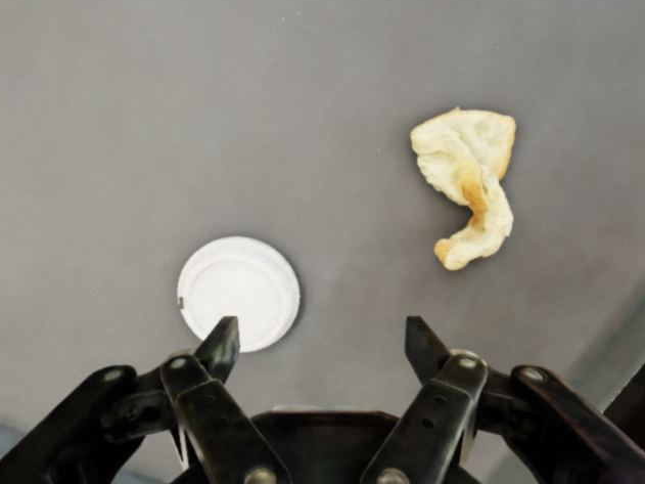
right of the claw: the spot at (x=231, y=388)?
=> No.
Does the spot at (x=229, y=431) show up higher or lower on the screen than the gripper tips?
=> Lower.
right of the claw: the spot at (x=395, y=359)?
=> Yes.
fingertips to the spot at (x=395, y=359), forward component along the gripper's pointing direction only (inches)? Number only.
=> 2.6
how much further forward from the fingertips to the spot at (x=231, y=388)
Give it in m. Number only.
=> 0.063
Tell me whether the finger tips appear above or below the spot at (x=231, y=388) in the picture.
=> Above.
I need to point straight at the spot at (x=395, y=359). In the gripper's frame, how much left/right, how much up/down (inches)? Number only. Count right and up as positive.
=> (2.5, -2.7)
